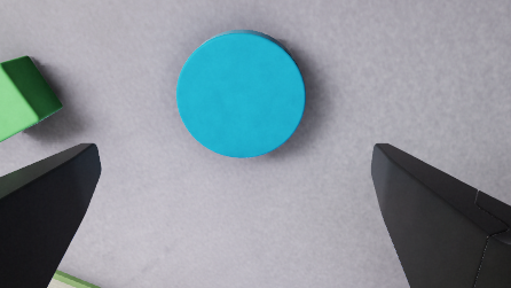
How far is the spot at column 44, row 127 laterally from where the fingertips are? Roughly is fine. Reply in plain English. The lateral shift required before the jaws line up with the spot at column 44, row 127 is 0.09 meters to the left.
Would you say the blue round disc at column 240, row 119 is less than 0.022 meters from the gripper's fingertips? no
Does the end effector have to travel left to line up with the spot at column 195, row 44? yes
Per the end effector's camera, does it need to go up or down to point at the spot at column 195, row 44? Reply in plain English. To be aimed dead at the spot at column 195, row 44, I should move in my camera view up.
How far forward, along the gripper's axis, is the spot at column 44, row 127 from the tips of the jaws? Roughly is fine. Reply in plain English. The approach-axis offset between the TCP and the spot at column 44, row 127 is 0.06 meters.
Would a 0.03 meters advance of the TCP along its approach vector fall short of the spot at column 195, row 44? yes
